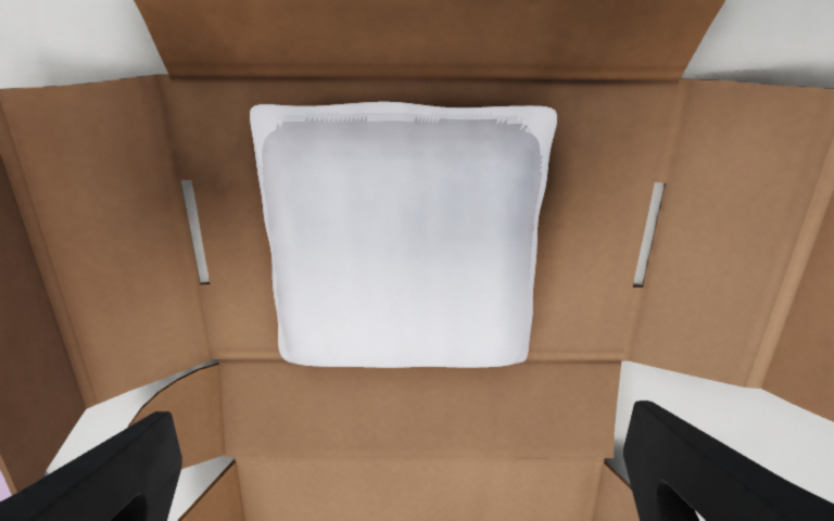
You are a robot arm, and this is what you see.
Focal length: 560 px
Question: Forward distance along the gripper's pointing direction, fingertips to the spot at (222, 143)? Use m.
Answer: 0.082 meters.

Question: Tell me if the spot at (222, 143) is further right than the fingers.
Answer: Nope.

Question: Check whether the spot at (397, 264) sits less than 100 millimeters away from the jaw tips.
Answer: Yep.

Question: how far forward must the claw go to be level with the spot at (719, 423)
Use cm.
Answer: 8.5 centimeters.

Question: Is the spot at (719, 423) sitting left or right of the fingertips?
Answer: Right.

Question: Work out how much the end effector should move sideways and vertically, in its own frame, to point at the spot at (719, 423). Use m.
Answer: Right 0.123 meters, then down 0.078 meters.

